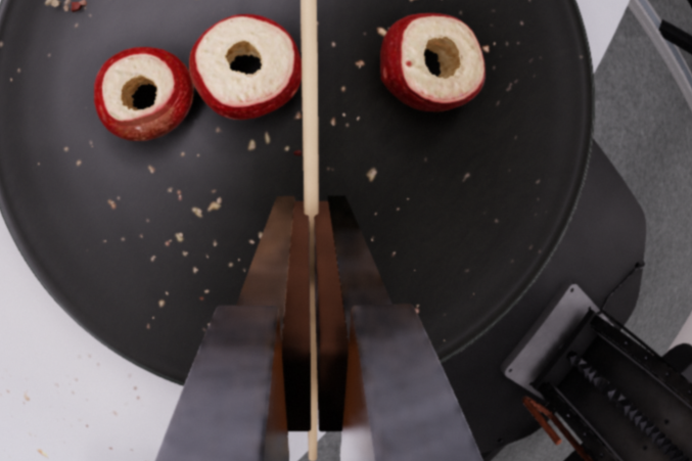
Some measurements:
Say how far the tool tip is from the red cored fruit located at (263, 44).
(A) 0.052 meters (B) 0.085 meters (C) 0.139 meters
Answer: (A) 0.052 meters
